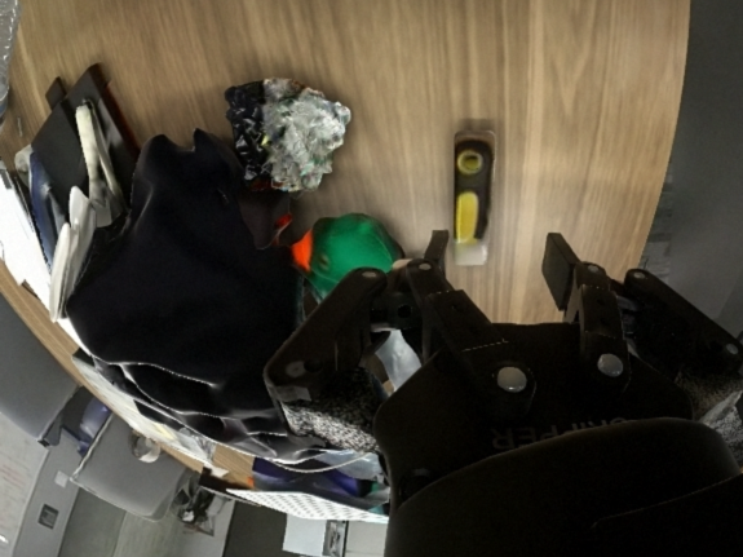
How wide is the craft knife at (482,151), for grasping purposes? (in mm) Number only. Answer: 26
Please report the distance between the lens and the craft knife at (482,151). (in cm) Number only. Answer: 21.3
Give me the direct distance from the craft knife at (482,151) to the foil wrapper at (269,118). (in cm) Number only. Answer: 13.1
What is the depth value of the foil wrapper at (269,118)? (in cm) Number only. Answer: 18.7
